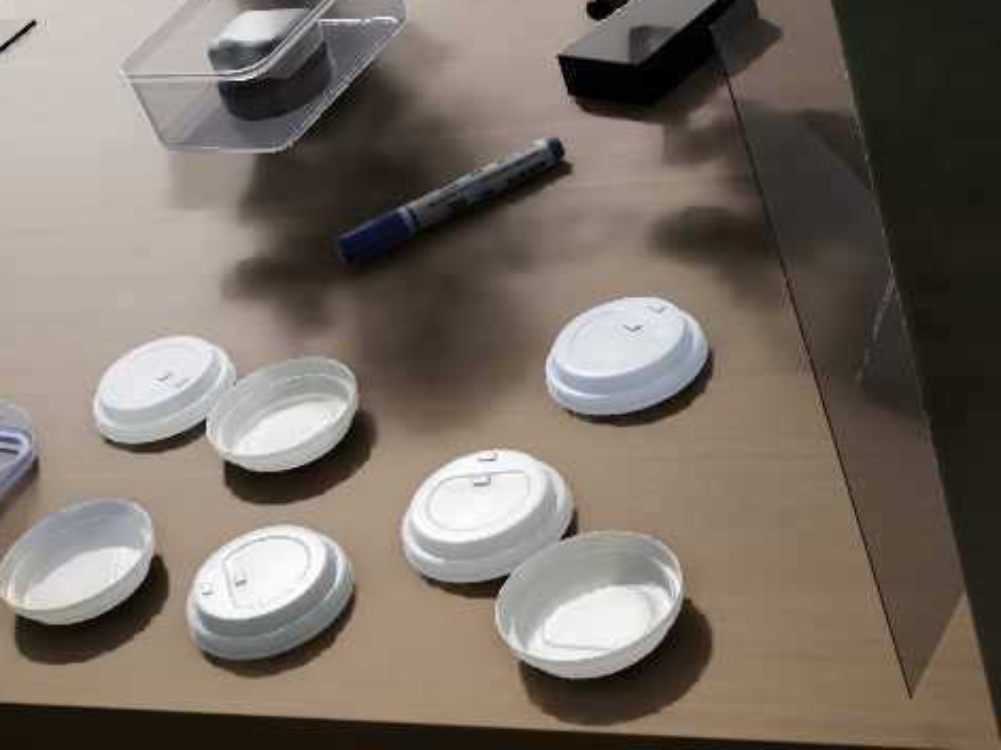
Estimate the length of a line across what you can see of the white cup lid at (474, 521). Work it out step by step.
Real span ~ 8.1 cm
Edge pixels: (412, 563), (552, 469)
Apparent span = sqrt((552 - 412)**2 + (563 - 469)**2) = 169 px
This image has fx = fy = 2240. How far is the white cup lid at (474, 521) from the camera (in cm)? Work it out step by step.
Distance from the camera = focal length * real span / apparent span = 2240 * 8.1 / 169 = 107.4 cm
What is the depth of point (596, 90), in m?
1.358
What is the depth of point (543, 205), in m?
1.280
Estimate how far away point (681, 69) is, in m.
1.344
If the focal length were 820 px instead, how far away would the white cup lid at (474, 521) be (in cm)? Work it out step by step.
Distance from the camera = focal length * real span / apparent span = 820 * 8.1 / 169 = 39.3 cm
